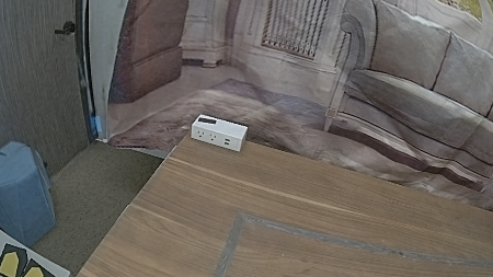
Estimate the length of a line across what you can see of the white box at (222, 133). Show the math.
True size ≈ 14.6 cm
Opposite edges: (191, 124), (244, 140)
Size in pixels = √((244 − 191)² + (140 − 124)²) = 55 px
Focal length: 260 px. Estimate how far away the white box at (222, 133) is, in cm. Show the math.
Distance from the camera = focal length × true size / size in pixels = 260 × 14.6 / 55 = 69.0 cm
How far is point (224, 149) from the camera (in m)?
0.688
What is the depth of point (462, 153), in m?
0.544
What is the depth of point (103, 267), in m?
0.360
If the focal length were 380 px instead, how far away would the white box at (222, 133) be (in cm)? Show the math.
Distance from the camera = focal length × true size / size in pixels = 380 × 14.6 / 55 = 100.9 cm
